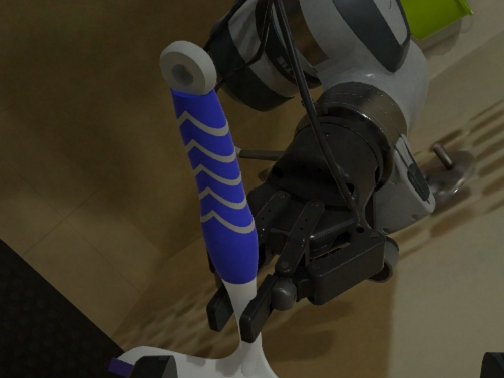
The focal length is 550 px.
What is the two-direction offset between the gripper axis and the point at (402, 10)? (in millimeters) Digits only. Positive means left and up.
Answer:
-72, 49
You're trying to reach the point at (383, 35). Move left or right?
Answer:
right
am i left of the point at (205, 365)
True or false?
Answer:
False.
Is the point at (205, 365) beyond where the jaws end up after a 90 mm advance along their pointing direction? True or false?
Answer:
True.
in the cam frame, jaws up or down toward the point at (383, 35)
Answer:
up
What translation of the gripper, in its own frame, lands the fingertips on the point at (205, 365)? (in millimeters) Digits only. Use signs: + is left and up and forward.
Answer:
77, -164, 208
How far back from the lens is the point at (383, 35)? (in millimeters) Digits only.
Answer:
455
